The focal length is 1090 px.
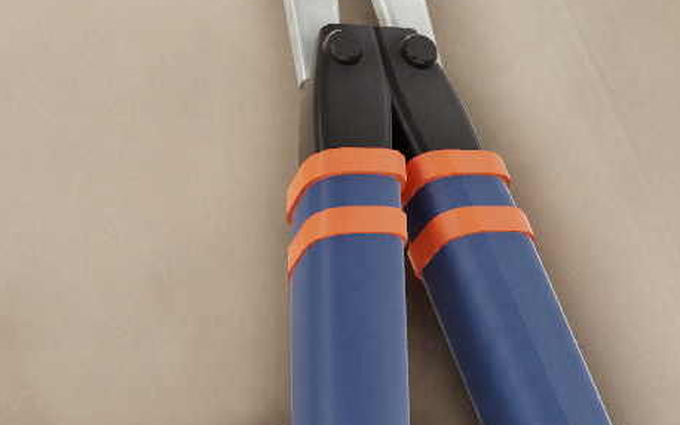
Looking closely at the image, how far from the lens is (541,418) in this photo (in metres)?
0.183

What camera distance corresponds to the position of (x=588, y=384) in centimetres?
18.8

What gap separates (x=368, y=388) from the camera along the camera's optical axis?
0.174 meters

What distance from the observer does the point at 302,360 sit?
183 mm

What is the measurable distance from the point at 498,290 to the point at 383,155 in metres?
0.032

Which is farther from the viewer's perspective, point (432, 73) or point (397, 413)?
point (432, 73)

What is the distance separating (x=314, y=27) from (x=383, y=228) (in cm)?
5.2

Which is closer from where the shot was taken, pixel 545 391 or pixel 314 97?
pixel 545 391

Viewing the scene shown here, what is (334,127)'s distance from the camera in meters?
0.201

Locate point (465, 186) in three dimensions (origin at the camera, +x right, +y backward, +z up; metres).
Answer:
(0.023, -0.200, 0.005)

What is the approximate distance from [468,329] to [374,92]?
0.048m

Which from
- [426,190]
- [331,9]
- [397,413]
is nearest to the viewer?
[397,413]

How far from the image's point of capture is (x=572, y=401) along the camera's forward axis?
0.606 ft

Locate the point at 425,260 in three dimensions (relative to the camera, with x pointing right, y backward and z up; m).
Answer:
(0.016, -0.204, -0.009)

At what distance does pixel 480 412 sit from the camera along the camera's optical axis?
0.196 metres

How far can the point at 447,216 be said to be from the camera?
0.647 feet

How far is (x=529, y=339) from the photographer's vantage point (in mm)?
188

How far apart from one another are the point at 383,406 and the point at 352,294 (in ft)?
0.064

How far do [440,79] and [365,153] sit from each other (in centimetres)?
2.9

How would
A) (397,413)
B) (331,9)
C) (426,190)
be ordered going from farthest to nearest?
1. (331,9)
2. (426,190)
3. (397,413)

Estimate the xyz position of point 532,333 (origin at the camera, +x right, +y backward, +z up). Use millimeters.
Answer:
(33, -189, -21)

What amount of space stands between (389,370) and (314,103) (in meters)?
0.055

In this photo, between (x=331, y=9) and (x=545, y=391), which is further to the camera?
(x=331, y=9)
